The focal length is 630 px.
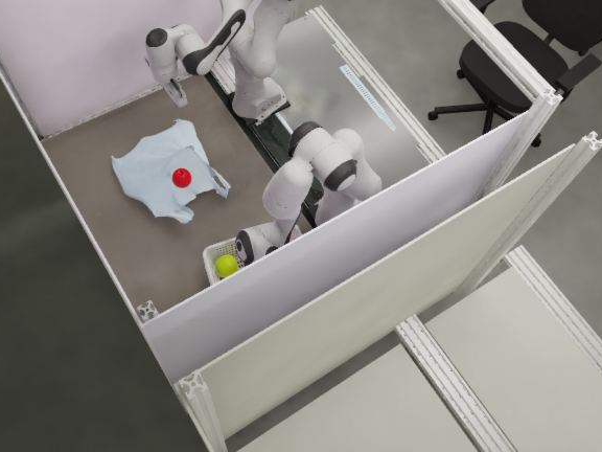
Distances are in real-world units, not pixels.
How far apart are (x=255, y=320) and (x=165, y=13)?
51.69 inches

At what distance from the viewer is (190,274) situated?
226.4cm

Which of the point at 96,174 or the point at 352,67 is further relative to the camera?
the point at 352,67

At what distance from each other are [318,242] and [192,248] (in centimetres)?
98.3

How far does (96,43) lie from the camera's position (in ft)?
7.55

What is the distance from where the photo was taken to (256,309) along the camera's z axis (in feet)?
5.20

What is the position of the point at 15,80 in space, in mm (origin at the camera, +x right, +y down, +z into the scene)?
(-995, -508, 2226)

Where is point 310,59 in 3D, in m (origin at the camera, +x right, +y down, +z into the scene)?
(0.043, -0.717, 2.726)

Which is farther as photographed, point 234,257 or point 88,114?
point 88,114

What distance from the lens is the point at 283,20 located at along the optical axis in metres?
2.18

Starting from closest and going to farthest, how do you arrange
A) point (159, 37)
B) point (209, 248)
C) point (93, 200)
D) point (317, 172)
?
point (317, 172) < point (159, 37) < point (209, 248) < point (93, 200)

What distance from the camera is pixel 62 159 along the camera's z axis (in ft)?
7.98

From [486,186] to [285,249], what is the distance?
77.8 centimetres

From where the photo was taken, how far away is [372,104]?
2.64 metres

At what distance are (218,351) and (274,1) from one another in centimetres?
117.5

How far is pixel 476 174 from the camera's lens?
1.72 metres

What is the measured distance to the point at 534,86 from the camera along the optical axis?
1467 millimetres
